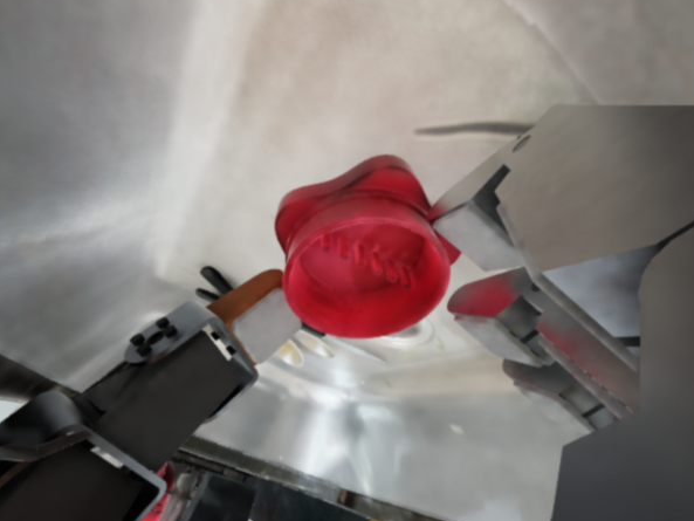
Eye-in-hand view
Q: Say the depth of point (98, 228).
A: 15.9 cm from the camera.
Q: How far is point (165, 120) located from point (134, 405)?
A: About 12.3 cm, straight-line.
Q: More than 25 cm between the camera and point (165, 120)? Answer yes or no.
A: no
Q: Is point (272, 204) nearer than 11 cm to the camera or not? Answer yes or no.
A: no
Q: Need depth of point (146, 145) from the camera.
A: Maybe 14.5 cm.
